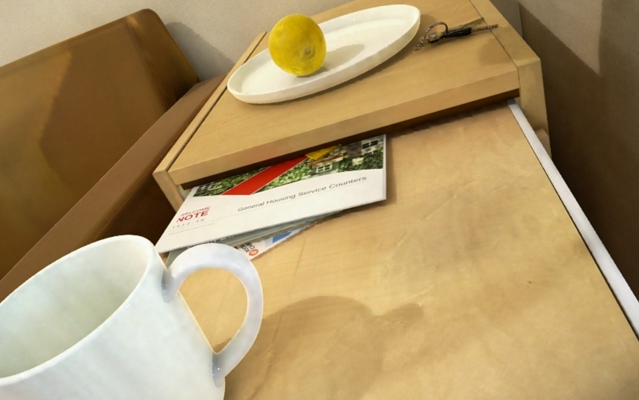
Question: What's the distance from my viewpoint to point x=7, y=100?
Answer: 99.0 cm

Question: Let me check the distance from the flat grey-green rectangle at pixel x=261, y=234 to the yellow lemon at pixel x=288, y=45.
Answer: 25.9 cm

Question: Which one is farther, camera-wise: point x=127, y=137 or the keys at pixel x=424, y=40?
Answer: point x=127, y=137

Question: the depth at the yellow lemon at pixel x=288, y=45?
Answer: 54.9 cm

